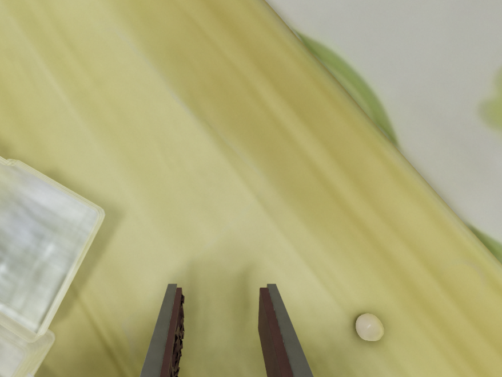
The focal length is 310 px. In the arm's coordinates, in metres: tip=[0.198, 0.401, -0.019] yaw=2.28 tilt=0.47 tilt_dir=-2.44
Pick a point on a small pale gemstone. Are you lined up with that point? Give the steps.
Small pale gemstone: pixel (371, 325)
Going straight down, the gripper lands at: (218, 289)
Gap right in the picture ≈ 0.079 m
Gap up in the picture ≈ -0.017 m
Picture right, in the arm's axes = (cos(yaw), sin(yaw)) = (cos(2.28), sin(2.28)) = (-0.651, 0.759)
Picture up, in the arm's axes = (-sin(yaw), cos(yaw)) = (-0.759, -0.651)
Move = gap right × picture right + gap up × picture up = 0.079 × (-0.651, 0.759) + (-0.017) × (-0.759, -0.651) = (-0.039, 0.071) m
New position = tip + move = (0.198, 0.401) + (-0.039, 0.071) = (0.159, 0.472) m
Length of the move = √((-0.039)² + 0.071²) = 0.081 m
Lined up (within 0.02 m)? 0.081 ≥ 0.02, so no
